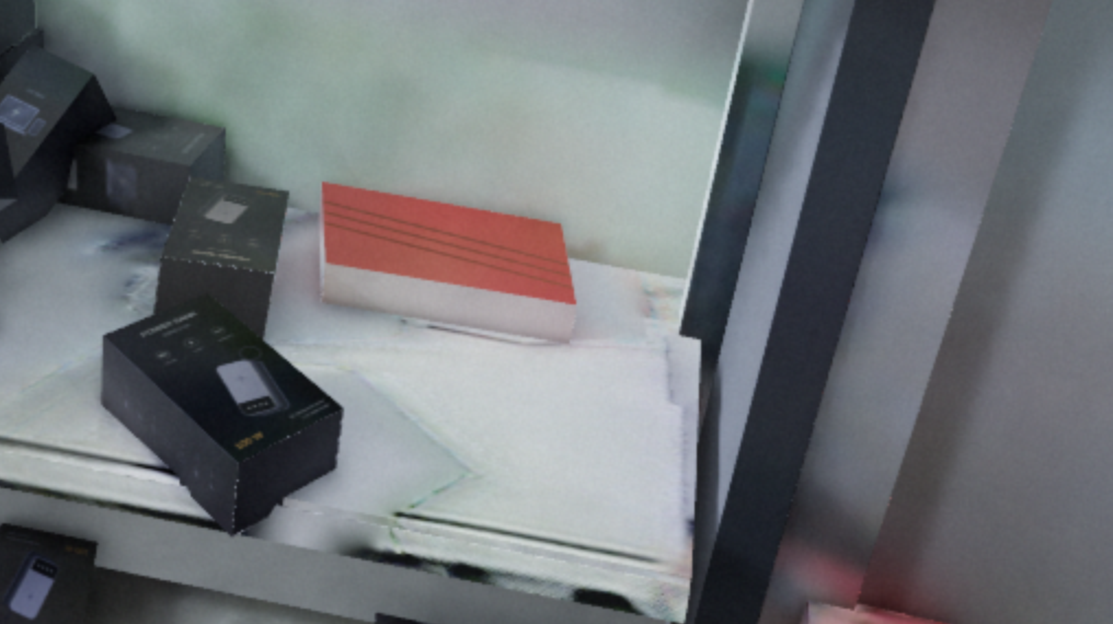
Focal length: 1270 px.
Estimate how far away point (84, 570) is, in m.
1.036
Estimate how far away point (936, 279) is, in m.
0.891
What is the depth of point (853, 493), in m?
0.971
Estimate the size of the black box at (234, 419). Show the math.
Real size ~ 19.1 cm
Endpoints: (137, 322), (302, 487)
Apparent size = sqrt((302 - 137)**2 + (487 - 322)**2) = 233 px
